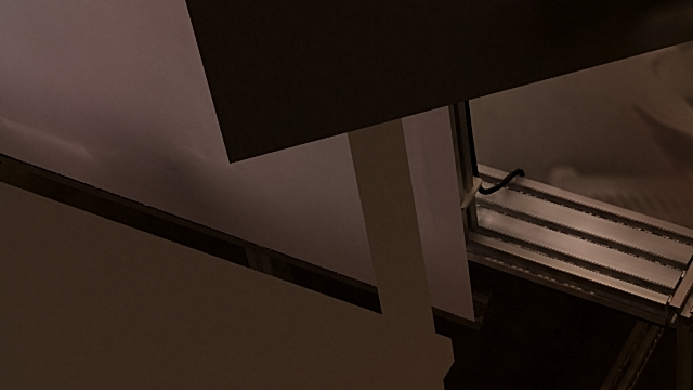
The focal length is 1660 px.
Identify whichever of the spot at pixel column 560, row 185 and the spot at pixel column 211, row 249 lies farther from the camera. spot at pixel column 211, row 249
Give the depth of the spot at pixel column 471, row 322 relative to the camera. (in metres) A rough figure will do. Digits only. 1.6
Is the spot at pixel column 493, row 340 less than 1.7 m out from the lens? nope
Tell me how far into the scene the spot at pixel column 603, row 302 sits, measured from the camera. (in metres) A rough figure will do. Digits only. 1.5
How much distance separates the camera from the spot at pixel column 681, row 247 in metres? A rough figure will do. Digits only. 1.5
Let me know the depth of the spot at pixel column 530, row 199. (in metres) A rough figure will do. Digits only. 1.5
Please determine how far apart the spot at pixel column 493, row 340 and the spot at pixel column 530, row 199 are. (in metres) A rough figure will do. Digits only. 0.9
